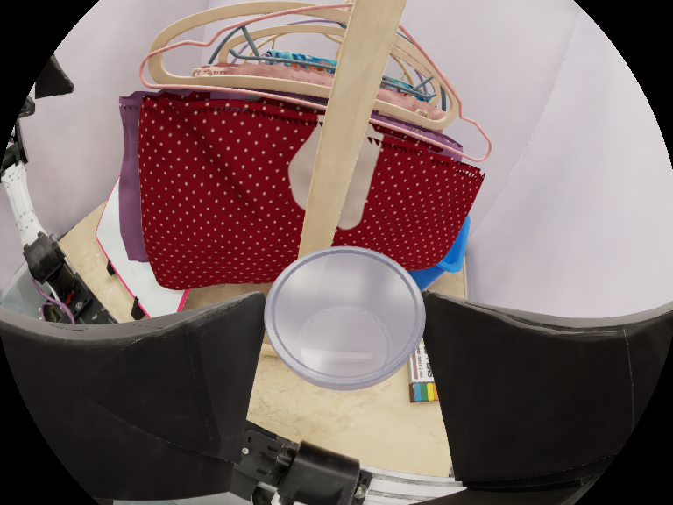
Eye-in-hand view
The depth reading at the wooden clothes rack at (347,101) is 10.5 centimeters.
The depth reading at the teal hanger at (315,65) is 26.9 centimeters.
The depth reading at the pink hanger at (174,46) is 11.6 centimeters.
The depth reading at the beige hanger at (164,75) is 15.3 centimeters.
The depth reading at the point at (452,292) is 56.9 centimeters.
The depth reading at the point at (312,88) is 23.1 centimeters.
